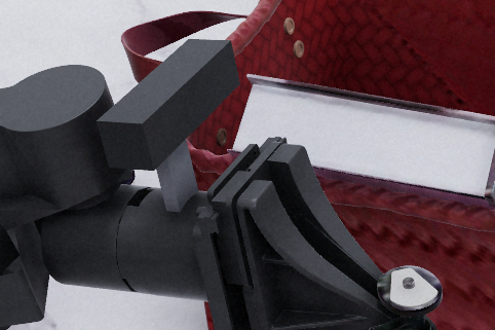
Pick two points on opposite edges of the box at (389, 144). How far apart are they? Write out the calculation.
True size ≈ 5.0 cm
Edges: (382, 186), (397, 99)
Size in pixels = sqrt((397 - 382)^2 + (186 - 99)^2) = 88 px
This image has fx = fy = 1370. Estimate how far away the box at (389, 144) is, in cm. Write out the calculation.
Distance = focal length * true size / size in pixels = 1370 * 5.0 / 88 = 77.8 cm
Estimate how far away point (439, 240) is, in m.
0.77
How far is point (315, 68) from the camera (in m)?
0.99
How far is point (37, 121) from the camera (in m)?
0.67
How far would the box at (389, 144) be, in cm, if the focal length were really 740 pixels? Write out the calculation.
Distance = focal length * true size / size in pixels = 740 * 5.0 / 88 = 42.0 cm
